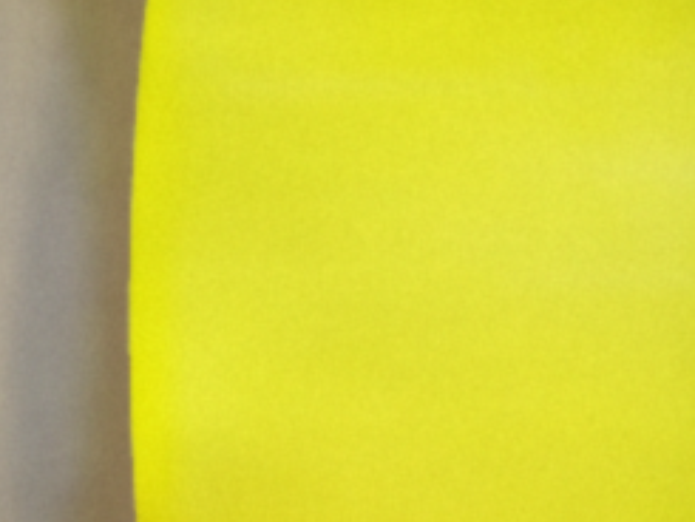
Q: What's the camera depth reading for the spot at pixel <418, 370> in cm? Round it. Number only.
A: 14
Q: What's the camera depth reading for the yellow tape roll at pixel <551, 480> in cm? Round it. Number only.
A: 14
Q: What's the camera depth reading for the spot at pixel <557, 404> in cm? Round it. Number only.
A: 14
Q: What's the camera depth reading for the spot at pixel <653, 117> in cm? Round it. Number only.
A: 14
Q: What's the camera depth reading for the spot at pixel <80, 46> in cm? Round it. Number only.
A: 19
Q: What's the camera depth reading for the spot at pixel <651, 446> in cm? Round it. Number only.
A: 14
